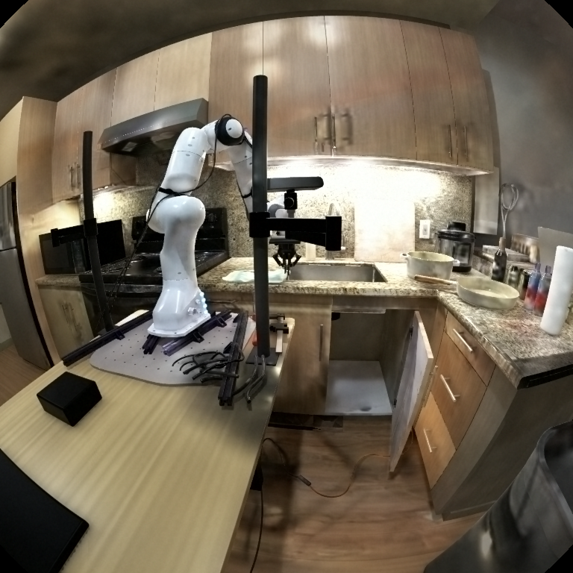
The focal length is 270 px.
* **estimated depth of the cupboard drawer located at x=430, y=428:** 0.962 m
* **the light cutting board located at x=383, y=227 range from camera:** 1.494 m
* **camera distance difference the cupboard door located at x=307, y=94 vs point x=514, y=301:** 0.373 m
* **point x=245, y=348 camera depth:** 0.731 m
* **point x=371, y=352 distance from viewpoint:** 1.840 m
* **depth of point x=230, y=105:** 1.185 m
